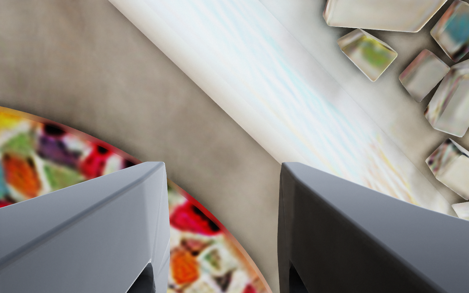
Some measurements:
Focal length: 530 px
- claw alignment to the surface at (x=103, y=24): 3 cm left, 1 cm up.
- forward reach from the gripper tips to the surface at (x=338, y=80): 7 cm.
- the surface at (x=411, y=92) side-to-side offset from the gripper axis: 5 cm right.
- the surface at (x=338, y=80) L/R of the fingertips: Right.
